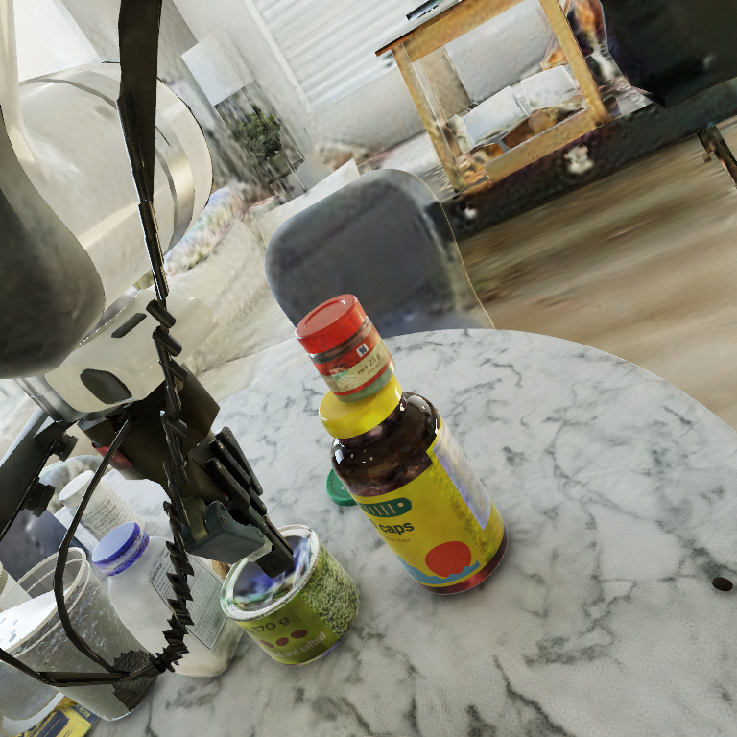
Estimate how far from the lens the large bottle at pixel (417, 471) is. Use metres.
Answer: 0.403
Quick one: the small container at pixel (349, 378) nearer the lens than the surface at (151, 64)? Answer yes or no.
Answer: no
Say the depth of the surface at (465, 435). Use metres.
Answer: 0.597
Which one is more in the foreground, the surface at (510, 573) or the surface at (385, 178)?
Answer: surface at (510, 573)
